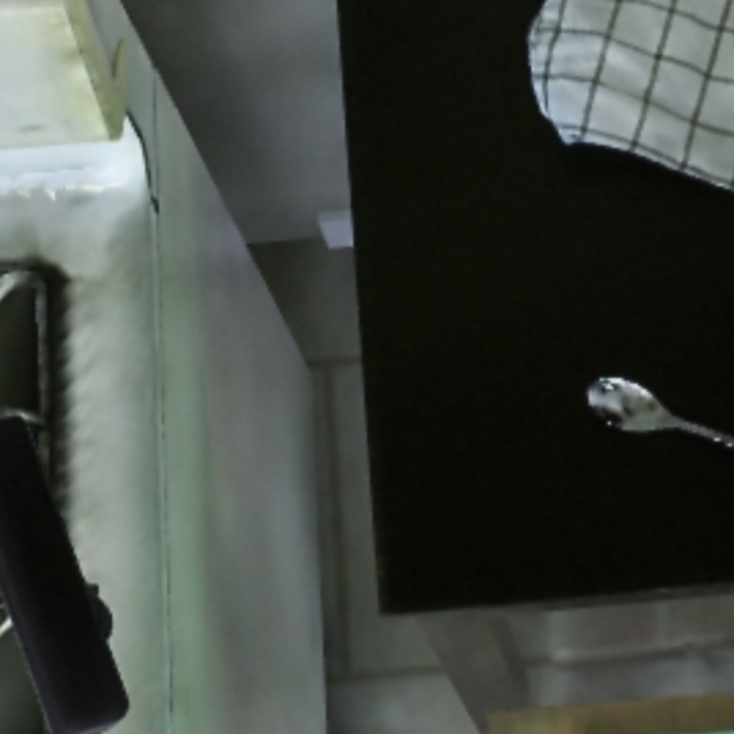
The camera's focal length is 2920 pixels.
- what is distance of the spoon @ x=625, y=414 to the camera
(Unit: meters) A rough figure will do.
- 2.0 meters
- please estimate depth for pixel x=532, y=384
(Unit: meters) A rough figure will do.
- 2.0 meters
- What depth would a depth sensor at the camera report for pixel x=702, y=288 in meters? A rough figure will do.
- 2.1 meters
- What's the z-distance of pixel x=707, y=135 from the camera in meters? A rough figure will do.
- 2.1 meters
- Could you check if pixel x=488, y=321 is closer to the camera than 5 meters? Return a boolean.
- true
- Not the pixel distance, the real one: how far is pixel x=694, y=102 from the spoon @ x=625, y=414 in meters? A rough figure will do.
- 0.2 meters
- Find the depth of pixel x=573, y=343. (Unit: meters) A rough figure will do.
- 2.1 meters
